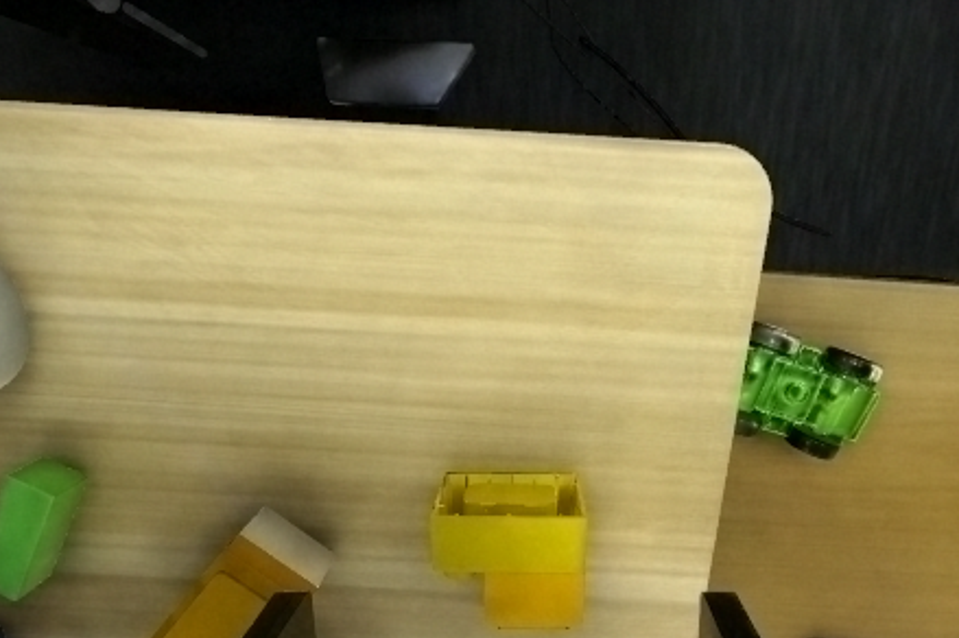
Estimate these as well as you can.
How far should the jaws open to grab the yellow block at (x=536, y=507)? [millimeters]
I'd estimate 47 mm.
Which has the larger depth value, the green toy car at (x=818, y=424) or the small green block at (x=36, y=507)?
The green toy car is the more distant one.
